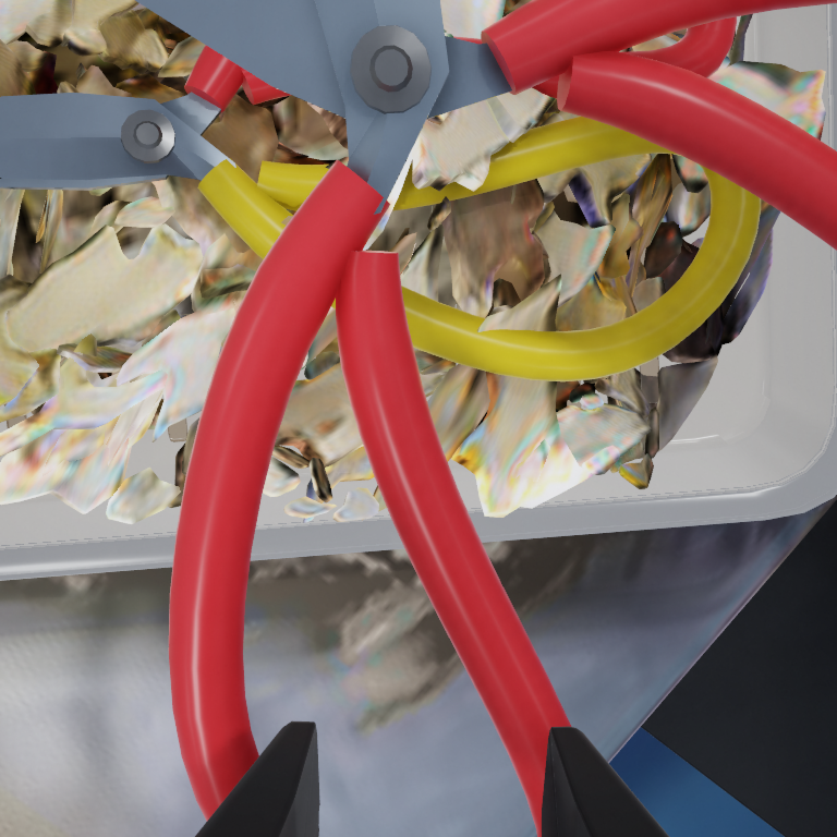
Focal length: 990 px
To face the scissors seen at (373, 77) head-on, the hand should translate 0.3 inches to the left and 2.6 inches up.
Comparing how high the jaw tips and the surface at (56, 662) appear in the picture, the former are lower.
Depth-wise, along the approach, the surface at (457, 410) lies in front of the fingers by 4.4 inches.
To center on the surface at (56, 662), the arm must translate left.
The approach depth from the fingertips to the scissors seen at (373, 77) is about 1.3 inches.
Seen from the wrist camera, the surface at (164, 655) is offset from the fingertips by 2.9 inches to the left.
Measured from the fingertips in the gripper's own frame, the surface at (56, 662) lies 4.0 inches to the left, 3.9 inches down and 5.4 inches forward.
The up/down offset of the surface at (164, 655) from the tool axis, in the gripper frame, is 3.8 inches down.
